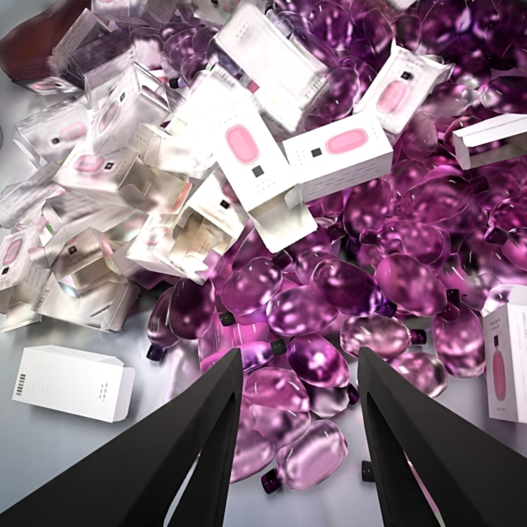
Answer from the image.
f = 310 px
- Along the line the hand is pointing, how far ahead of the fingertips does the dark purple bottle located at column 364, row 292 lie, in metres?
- 0.131 metres
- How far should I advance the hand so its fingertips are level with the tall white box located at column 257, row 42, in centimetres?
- 27.4 centimetres
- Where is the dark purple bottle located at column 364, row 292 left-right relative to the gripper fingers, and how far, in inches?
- 2.1 inches right
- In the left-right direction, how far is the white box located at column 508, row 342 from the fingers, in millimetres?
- 148 millimetres right
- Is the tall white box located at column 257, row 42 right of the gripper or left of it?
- Left
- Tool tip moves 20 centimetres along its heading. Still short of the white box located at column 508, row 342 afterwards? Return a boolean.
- False
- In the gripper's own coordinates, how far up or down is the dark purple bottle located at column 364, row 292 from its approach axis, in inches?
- 1.9 inches down
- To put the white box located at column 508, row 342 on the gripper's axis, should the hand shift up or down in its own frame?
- Down
